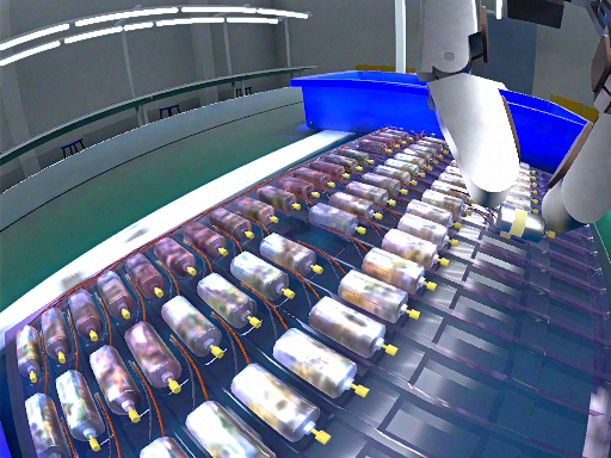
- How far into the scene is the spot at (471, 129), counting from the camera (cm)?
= 9.2
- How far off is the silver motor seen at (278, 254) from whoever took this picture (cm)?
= 11.6
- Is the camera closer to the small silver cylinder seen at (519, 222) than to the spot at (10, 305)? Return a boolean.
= True
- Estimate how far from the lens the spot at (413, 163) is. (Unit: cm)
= 19.6
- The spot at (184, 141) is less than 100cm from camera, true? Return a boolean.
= True
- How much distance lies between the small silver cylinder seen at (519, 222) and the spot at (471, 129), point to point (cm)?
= 4.6
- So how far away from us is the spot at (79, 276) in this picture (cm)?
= 14.9
